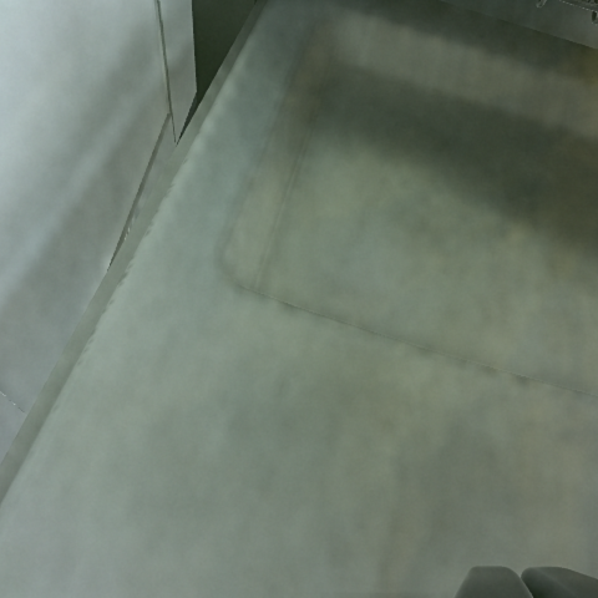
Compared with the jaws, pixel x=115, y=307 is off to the left.
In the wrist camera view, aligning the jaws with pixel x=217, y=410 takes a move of 89 mm to the left and 8 mm up.
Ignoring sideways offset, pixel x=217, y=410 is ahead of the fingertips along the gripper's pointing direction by 172 mm.
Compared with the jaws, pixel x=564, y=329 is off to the right.
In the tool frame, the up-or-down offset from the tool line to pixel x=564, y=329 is 36 mm up.
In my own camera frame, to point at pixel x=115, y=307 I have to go up.
